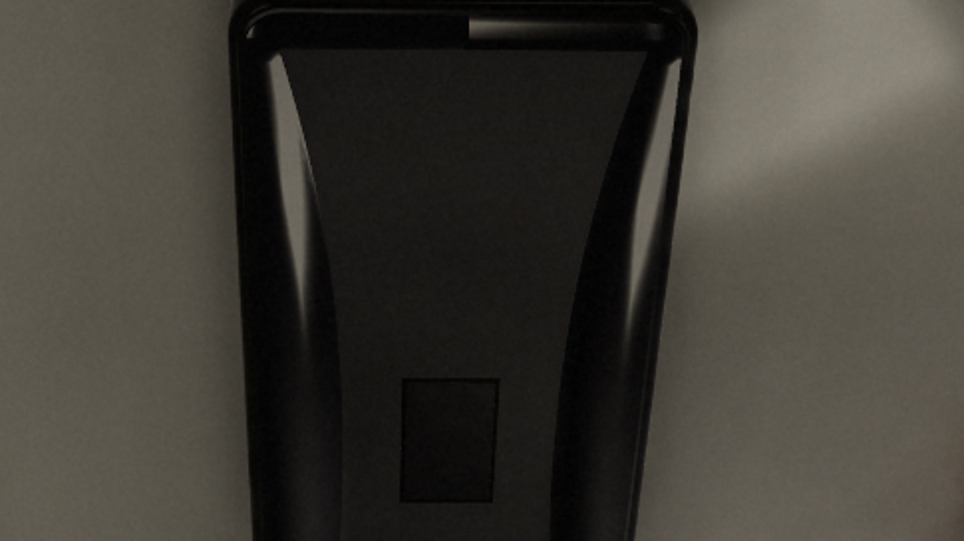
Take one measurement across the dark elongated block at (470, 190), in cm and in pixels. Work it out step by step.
Real span ~ 4.7 cm
Edge pixels: (234, 190), (679, 190)
Span in pixels = 679 - 234 = 445 px
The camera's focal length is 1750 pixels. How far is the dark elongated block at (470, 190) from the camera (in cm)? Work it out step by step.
Distance from the camera = focal length * real span / span in pixels = 1750 * 4.7 / 445 = 18.5 cm
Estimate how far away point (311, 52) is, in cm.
17.7
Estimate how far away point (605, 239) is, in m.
0.19
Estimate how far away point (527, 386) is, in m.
0.20
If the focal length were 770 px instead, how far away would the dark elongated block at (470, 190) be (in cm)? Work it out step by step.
Distance from the camera = focal length * real span / span in pixels = 770 * 4.7 / 445 = 8.1 cm
